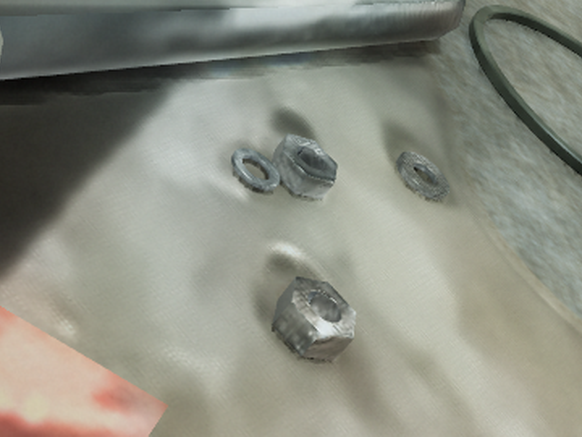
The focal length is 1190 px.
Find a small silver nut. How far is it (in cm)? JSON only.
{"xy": [317, 329], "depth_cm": 21.7}
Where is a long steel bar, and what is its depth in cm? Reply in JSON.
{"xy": [102, 13], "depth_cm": 23.1}
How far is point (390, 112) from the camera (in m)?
0.325
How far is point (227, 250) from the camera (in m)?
0.233
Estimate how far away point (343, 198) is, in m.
0.275
